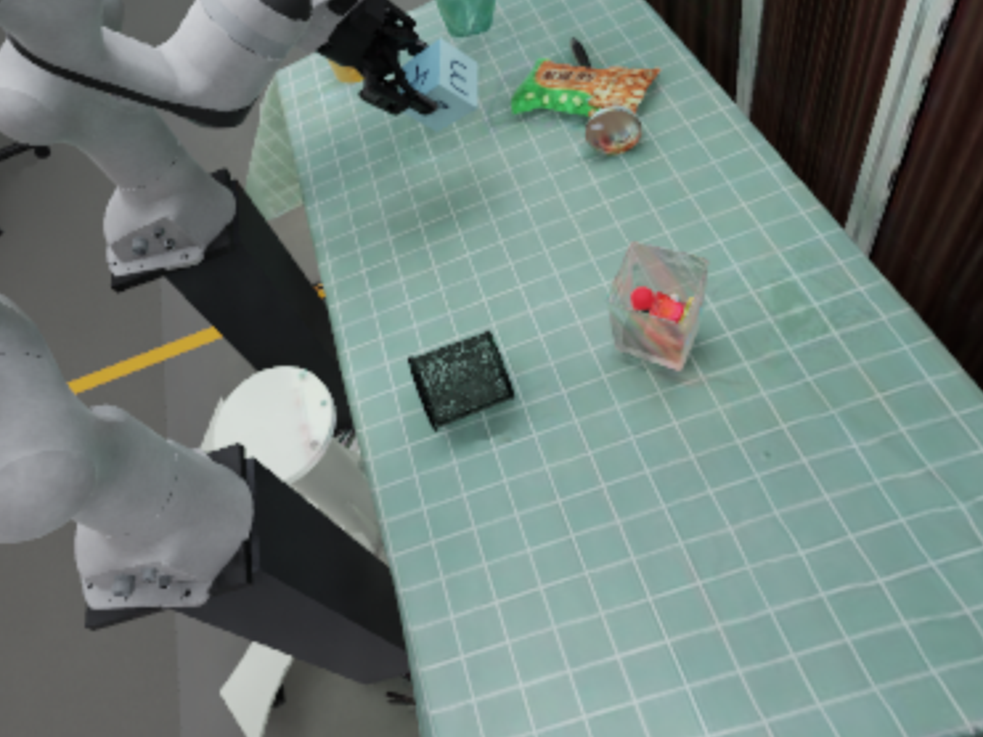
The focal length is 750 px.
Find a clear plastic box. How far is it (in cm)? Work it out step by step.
Position in the image: (631, 340)
Opposite edges: (638, 357), (674, 249)
Apparent size = sqrt((674 - 638)**2 + (357 - 249)**2) = 114 px
Actual size ~ 12.7 cm
Depth = focal length * actual size / apparent size = 750 * 12.7 / 114 = 83.6 cm
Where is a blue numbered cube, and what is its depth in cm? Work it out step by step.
Position in the image: (427, 78)
Opposite edges: (439, 37), (439, 129)
Apparent size = 129 - 37 = 92 px
Actual size ~ 10.9 cm
Depth = focal length * actual size / apparent size = 750 * 10.9 / 92 = 88.9 cm
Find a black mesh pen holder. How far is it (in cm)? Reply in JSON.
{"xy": [446, 414], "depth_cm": 81.9}
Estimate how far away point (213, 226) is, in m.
1.14
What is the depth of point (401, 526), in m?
0.82
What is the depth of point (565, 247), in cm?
95.6
